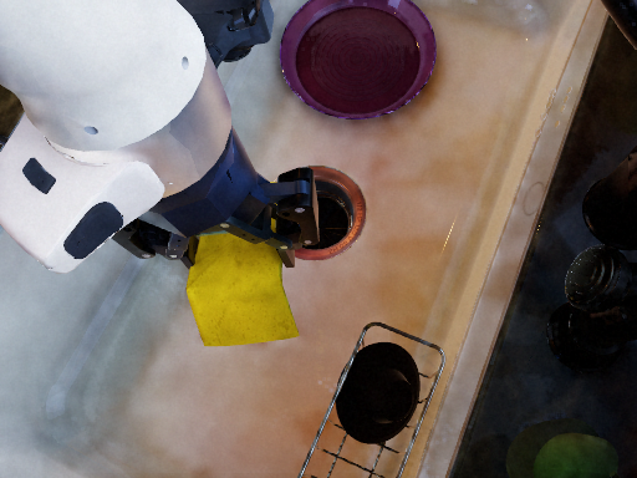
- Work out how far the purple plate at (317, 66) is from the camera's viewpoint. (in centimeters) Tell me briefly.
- Close to 77.3cm.
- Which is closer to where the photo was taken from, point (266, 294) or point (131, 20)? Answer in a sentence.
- Pretty sure it's point (131, 20).
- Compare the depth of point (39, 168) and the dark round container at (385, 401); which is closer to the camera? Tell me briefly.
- Should be point (39, 168).
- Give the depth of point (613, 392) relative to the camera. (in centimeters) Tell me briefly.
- 41.4cm from the camera.
